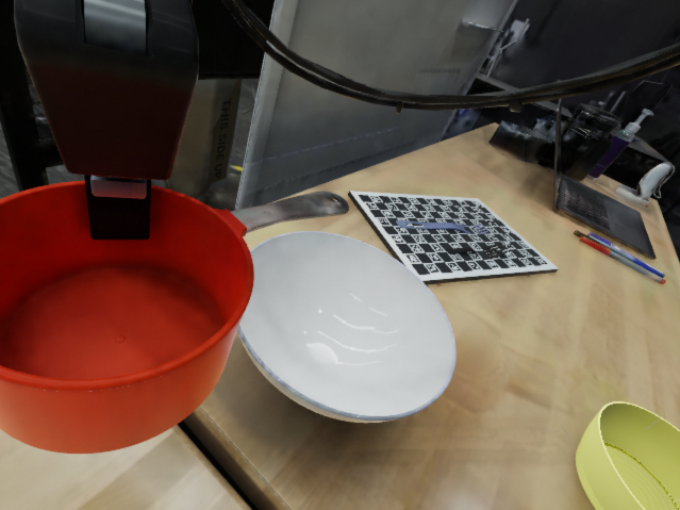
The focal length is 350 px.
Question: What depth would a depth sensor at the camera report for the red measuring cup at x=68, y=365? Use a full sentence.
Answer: The camera sees the red measuring cup at x=68, y=365 at a depth of 12.3 centimeters.

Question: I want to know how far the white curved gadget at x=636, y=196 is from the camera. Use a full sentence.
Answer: In camera coordinates, the white curved gadget at x=636, y=196 has a depth of 116.7 centimeters.

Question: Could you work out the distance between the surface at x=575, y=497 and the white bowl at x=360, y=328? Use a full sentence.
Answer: From the surface at x=575, y=497 to the white bowl at x=360, y=328 it is 21.7 centimeters.

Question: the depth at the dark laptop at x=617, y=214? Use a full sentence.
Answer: Seen from the camera, the dark laptop at x=617, y=214 lies at a depth of 93.3 centimeters.

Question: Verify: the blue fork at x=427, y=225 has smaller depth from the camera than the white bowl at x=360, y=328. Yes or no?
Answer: no

